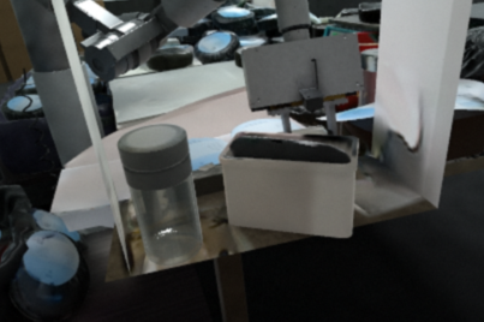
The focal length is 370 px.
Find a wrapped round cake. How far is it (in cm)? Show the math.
Pixel: (42, 274)
Endpoints: (19, 266), (88, 290)
Size in pixels = sqrt((88 - 19)**2 + (290 - 266)**2) = 73 px
Real size ~ 19.1 cm
Depth = focal length * real size / size in pixels = 370 * 19.1 / 73 = 96.8 cm
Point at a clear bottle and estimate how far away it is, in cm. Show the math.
Pixel: (165, 225)
Endpoints: (139, 228), (199, 215)
Size in pixels = sqrt((199 - 139)**2 + (228 - 215)**2) = 61 px
Real size ~ 7.1 cm
Depth = focal length * real size / size in pixels = 370 * 7.1 / 61 = 43.1 cm
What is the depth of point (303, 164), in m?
0.437
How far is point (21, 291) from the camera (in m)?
0.858
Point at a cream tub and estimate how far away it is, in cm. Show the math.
Pixel: (252, 185)
Endpoints: (223, 178), (355, 187)
Size in pixels = sqrt((355 - 223)**2 + (187 - 178)**2) = 132 px
Real size ~ 16.3 cm
Depth = focal length * real size / size in pixels = 370 * 16.3 / 132 = 45.7 cm
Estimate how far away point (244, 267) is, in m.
1.541
